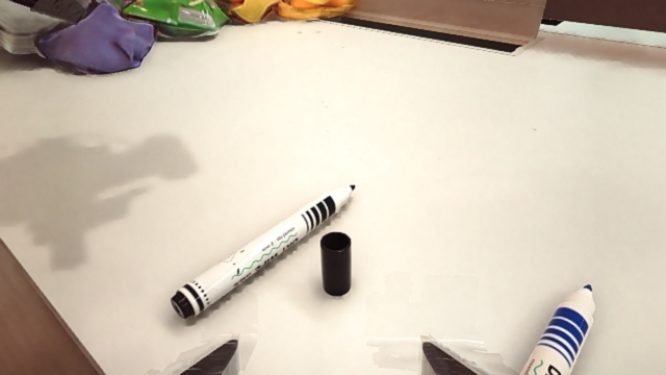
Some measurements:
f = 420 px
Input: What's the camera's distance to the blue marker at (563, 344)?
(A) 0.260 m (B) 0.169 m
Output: B
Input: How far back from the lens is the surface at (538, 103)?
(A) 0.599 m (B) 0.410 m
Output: B
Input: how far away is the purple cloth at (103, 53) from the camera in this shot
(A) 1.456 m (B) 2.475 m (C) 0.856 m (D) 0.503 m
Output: D
